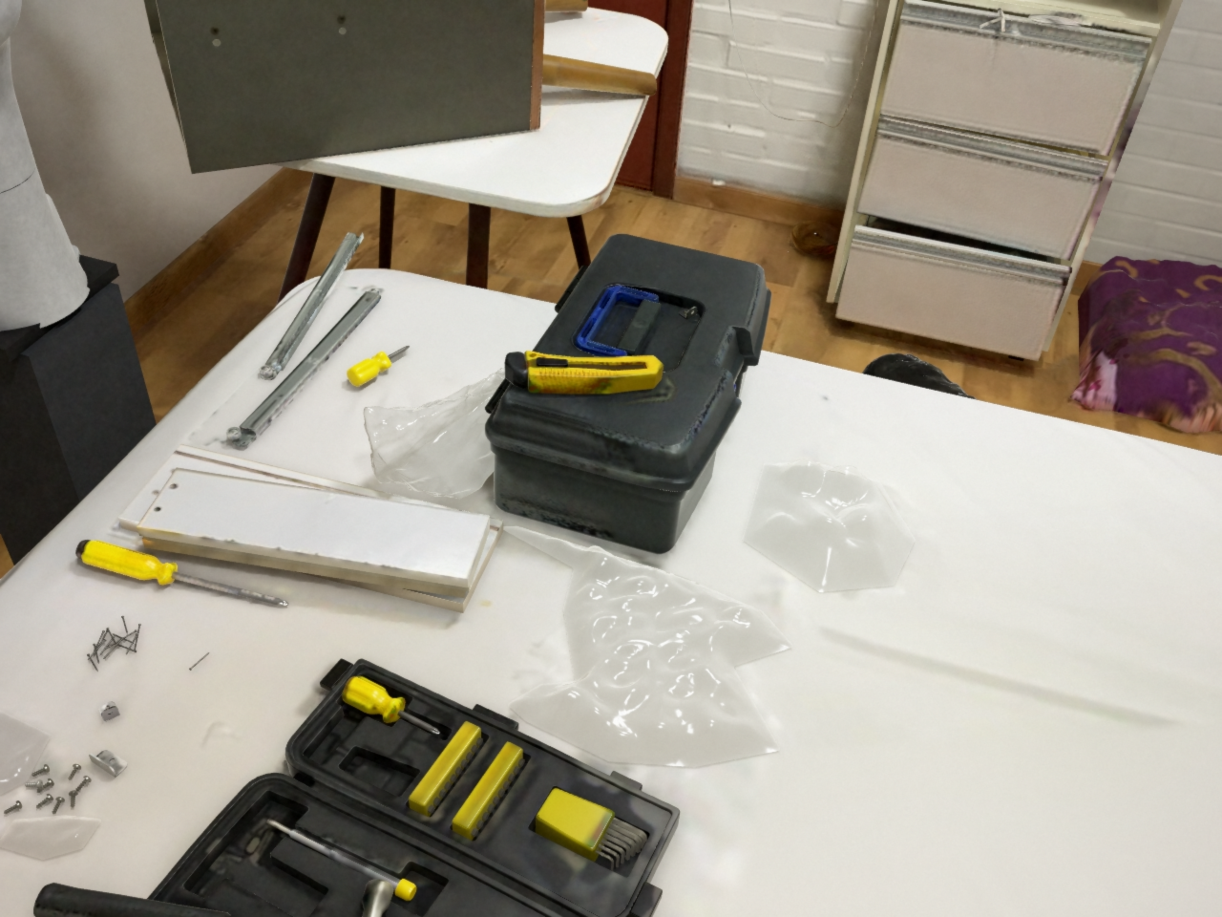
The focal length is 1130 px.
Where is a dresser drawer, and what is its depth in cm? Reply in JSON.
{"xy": [1070, 107], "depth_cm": 208.2}
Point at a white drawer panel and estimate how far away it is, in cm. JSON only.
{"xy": [239, 522], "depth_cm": 101.5}
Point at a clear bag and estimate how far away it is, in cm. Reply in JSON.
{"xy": [844, 505], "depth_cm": 111.7}
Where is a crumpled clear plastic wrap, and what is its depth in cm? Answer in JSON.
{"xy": [686, 694], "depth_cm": 94.5}
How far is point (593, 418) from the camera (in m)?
1.02
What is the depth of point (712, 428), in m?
1.05
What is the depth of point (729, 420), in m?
1.08
